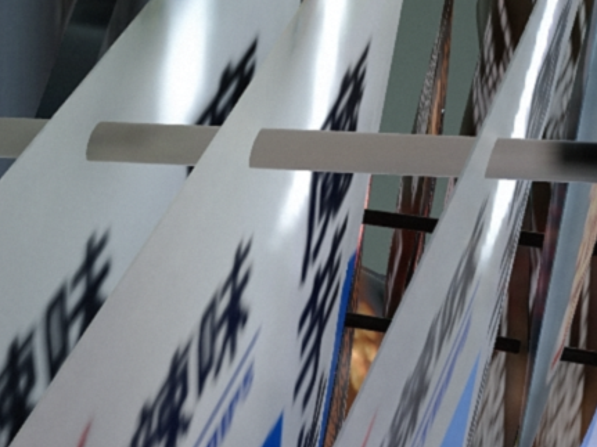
Is point (x=132, y=43) less than 30 cm away from where the picture was taken? True or false? true
Say the depth of point (x=179, y=136). The distance between the lens and point (x=179, y=136) is 23.5 cm.
Tell me how far into the scene point (x=409, y=71) sits, measured from the camera. The distance from the camera to point (x=409, y=71) is 131.0 cm.
Report the depth value at point (x=398, y=105). Measured from the camera, point (x=398, y=105) is 133.3 cm away.
Depth estimate for point (x=437, y=212), please. By my estimate, point (x=437, y=212) is 139.9 cm from the camera.
Point (x=42, y=248) vs point (x=180, y=92), which is nearer the lens? Looking at point (x=42, y=248) and point (x=180, y=92), what sits nearer the lens is point (x=42, y=248).
Please determine how far apart point (x=179, y=136) and point (x=409, y=71) are. The 3D distance between point (x=179, y=136) and point (x=409, y=71) comes to 108.5 cm.
Let me check the distance from point (x=132, y=43) to point (x=398, y=105). In the real scene, point (x=132, y=43) and point (x=398, y=105) are separated by 109.9 cm, point to point.
